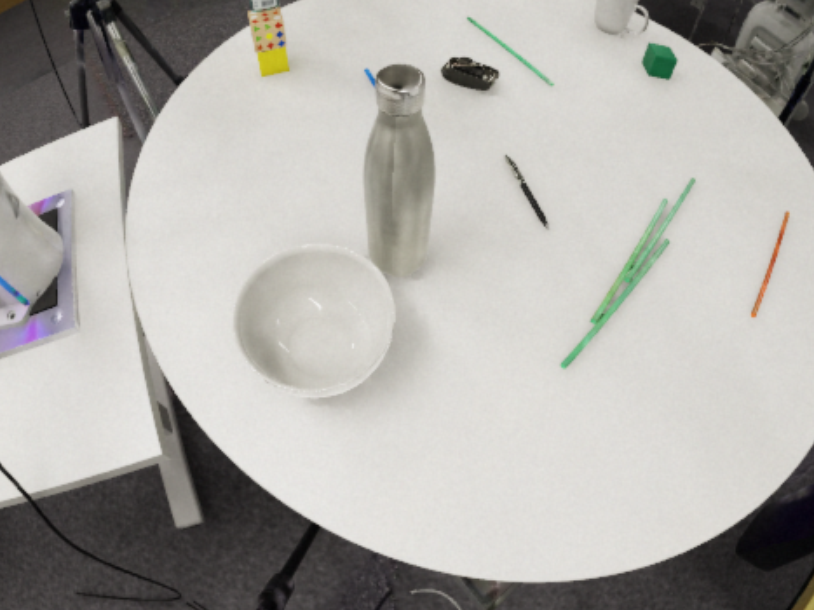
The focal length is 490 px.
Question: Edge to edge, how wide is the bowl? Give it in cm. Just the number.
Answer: 15.2

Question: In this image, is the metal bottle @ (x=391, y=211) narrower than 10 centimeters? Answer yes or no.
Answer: yes

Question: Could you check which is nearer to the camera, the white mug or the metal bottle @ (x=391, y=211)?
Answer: metal bottle

